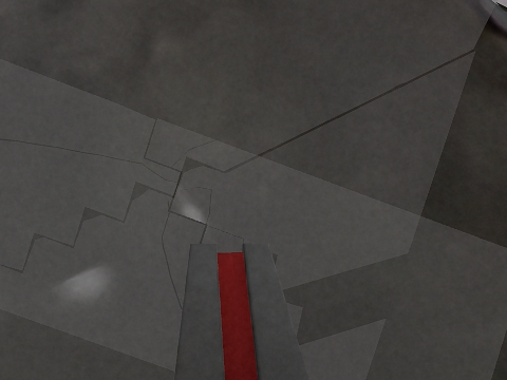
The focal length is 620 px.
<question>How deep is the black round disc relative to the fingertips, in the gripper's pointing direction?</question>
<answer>5.7 cm ahead.</answer>
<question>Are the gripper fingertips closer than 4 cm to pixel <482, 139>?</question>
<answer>No</answer>
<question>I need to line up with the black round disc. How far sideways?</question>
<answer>7.0 cm right or so.</answer>
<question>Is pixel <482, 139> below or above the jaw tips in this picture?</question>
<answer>Pixel <482, 139> appears above the jaw tips in the picture.</answer>
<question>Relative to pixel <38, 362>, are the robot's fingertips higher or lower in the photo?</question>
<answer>In the photo, the robot's fingertips appear higher than pixel <38, 362>.</answer>
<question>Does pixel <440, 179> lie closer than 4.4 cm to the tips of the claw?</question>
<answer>No</answer>
